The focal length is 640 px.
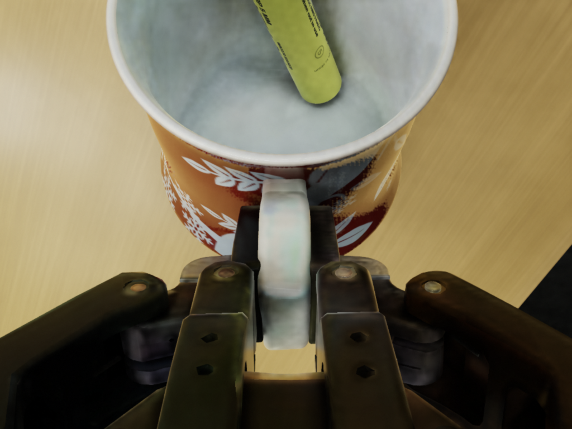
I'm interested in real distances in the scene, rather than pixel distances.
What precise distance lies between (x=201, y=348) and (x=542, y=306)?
1406 millimetres

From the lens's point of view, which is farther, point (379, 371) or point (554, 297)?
point (554, 297)

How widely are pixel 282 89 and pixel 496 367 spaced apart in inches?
6.50

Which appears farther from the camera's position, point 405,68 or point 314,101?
point 314,101

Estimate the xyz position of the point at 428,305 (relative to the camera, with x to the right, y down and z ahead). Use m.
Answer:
(0.029, 0.018, 0.128)

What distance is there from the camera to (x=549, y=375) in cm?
10.8

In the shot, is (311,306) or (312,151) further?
(312,151)

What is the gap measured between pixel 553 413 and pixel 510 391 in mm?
18

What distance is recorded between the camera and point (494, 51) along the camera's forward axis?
0.287 meters

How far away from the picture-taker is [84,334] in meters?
0.120

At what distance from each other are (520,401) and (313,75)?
0.146m

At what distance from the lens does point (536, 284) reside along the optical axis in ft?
1.202

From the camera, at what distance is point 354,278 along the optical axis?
0.447ft

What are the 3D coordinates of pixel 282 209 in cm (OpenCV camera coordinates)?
(-0.1, -0.1, 15.5)

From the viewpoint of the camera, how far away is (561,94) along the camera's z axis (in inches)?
11.78

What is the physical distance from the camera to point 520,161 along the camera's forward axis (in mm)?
320

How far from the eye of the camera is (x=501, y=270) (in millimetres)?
360
